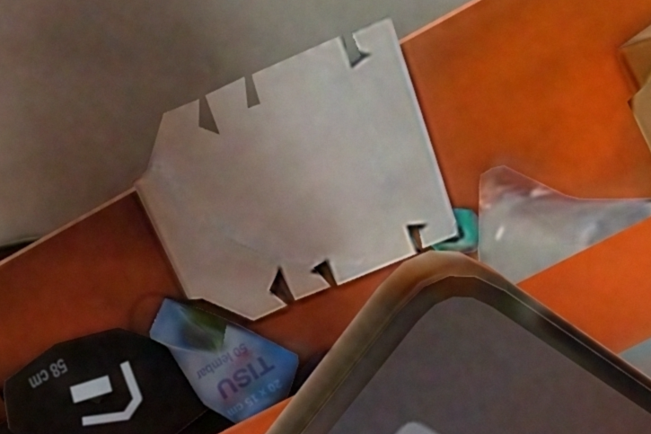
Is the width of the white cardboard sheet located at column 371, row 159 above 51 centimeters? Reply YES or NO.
NO
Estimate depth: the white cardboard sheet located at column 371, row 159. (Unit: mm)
I'd say 813 millimeters.
